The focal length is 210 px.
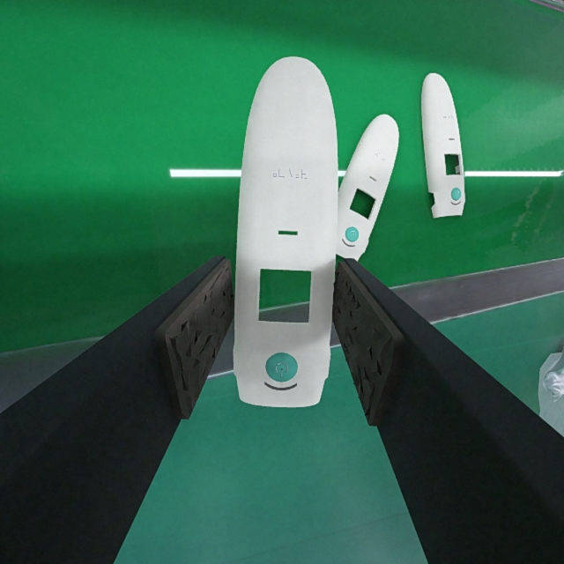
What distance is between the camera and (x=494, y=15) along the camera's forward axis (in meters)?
0.220

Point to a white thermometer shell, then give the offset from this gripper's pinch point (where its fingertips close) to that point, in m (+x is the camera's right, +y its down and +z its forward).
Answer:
(304, 116), offset (0.008, -0.062, -0.009)

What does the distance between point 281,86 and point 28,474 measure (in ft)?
0.349

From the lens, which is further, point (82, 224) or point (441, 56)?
point (441, 56)

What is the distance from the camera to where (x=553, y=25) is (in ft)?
0.807

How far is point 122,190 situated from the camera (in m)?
0.132

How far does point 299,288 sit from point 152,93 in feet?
0.544

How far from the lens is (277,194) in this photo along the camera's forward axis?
0.073 meters

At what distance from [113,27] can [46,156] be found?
9.3cm

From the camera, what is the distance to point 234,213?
150 mm

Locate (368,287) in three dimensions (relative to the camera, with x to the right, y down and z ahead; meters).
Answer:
(0.023, 0.001, 0.053)

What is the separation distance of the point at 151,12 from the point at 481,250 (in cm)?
34.0

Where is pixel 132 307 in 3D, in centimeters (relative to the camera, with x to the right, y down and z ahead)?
(-9.7, 1.7, 13.3)

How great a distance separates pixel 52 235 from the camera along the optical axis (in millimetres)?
122

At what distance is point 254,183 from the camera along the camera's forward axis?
0.074 metres

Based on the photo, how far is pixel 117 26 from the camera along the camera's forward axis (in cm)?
13.1

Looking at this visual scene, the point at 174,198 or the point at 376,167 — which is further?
the point at 376,167

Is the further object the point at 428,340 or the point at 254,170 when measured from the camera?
the point at 254,170
